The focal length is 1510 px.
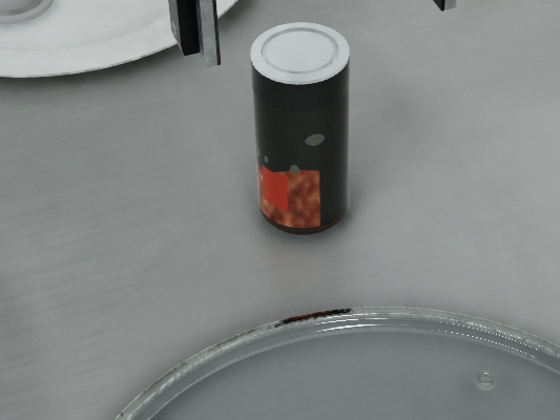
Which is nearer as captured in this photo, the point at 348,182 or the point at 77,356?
the point at 77,356

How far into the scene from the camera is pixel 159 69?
0.765m

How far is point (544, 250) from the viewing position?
0.659m

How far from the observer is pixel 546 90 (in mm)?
743

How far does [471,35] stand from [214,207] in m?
0.181

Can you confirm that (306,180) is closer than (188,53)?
No

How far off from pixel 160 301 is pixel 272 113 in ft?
0.309

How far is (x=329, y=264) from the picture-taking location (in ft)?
2.156

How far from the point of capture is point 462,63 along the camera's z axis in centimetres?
76.1

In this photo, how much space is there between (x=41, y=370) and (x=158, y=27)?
0.727ft

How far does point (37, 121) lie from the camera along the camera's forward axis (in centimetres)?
73.7

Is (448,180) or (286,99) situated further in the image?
(448,180)

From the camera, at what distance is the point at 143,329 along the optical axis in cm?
63.2

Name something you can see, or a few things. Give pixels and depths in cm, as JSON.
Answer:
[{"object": "small spice jar", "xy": [290, 189], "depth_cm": 65.0}]

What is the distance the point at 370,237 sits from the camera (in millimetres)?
669

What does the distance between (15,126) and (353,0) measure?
19.6cm

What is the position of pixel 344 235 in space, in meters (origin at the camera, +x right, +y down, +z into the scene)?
(0.028, 0.011, 0.670)

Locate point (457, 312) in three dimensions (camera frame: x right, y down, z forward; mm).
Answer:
(75, 43, 634)
